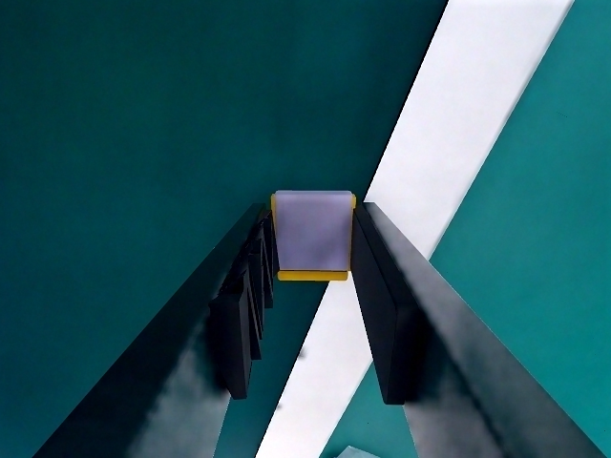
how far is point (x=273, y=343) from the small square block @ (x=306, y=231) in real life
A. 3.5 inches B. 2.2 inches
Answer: A
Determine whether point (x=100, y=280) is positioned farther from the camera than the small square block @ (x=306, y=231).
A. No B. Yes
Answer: B
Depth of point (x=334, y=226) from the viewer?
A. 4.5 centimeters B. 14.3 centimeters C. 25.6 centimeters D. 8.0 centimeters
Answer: D
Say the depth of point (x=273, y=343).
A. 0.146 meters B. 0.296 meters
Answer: A
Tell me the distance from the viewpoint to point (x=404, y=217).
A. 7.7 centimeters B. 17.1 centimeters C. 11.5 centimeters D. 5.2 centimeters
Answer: C
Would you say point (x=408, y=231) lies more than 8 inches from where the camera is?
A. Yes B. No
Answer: B
